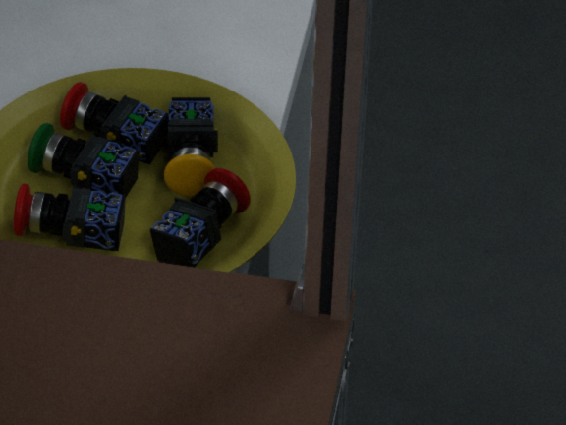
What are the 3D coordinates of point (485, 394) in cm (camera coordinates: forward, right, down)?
(228.4, 23.2, 20.7)

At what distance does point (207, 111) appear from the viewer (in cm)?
153.2

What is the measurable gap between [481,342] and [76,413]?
114.2 cm

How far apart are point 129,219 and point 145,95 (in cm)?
13.1

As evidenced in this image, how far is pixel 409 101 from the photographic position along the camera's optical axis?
2649 millimetres

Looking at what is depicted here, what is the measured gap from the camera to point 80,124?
1537mm

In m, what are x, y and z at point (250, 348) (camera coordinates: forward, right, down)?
(1.301, -0.021, 0.088)

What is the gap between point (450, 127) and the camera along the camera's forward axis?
2614 millimetres

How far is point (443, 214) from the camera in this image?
2.494 meters

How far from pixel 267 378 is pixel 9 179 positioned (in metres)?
0.334

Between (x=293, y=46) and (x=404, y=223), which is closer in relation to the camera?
(x=293, y=46)

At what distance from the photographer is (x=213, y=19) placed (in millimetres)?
1672

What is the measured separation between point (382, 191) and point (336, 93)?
1.334 metres

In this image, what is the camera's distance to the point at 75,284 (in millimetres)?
1339

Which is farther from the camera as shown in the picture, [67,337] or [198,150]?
[198,150]

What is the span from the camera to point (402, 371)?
2.305 metres

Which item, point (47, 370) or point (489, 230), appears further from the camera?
point (489, 230)

